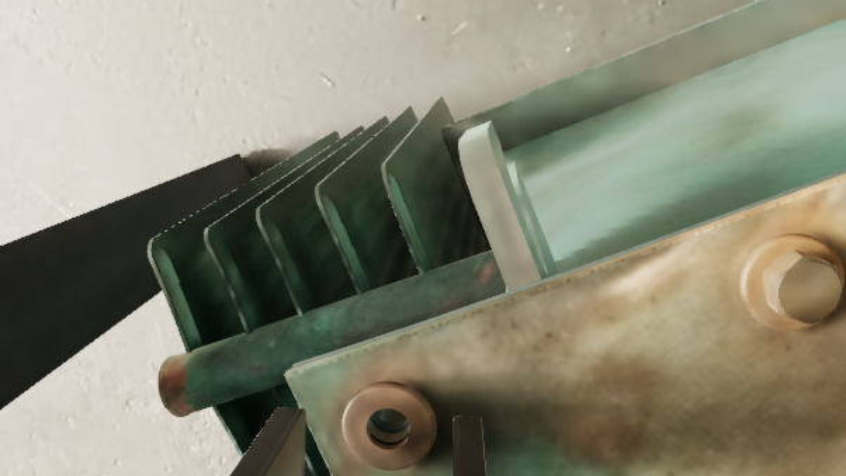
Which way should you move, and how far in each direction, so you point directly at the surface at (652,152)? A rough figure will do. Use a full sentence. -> Along its own axes, the gripper should go toward the surface at (652,152) by 14 cm right and 6 cm up.
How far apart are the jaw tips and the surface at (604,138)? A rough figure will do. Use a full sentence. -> The distance separating the surface at (604,138) from the fingertips is 40 cm.
